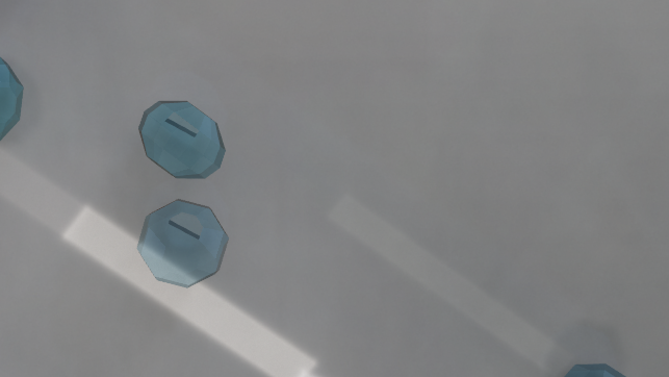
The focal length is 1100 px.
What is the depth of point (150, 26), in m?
0.13
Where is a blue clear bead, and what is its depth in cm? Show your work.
Pixel: (176, 247)
Edges: (146, 265), (218, 221)
Apparent size = sqrt((218 - 146)^2 + (265 - 221)^2) = 84 px
Actual size: about 1.0 cm
Distance = focal length * actual size / apparent size = 1100 * 1.0 / 84 = 13.1 cm
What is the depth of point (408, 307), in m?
0.14
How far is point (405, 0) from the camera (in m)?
0.13
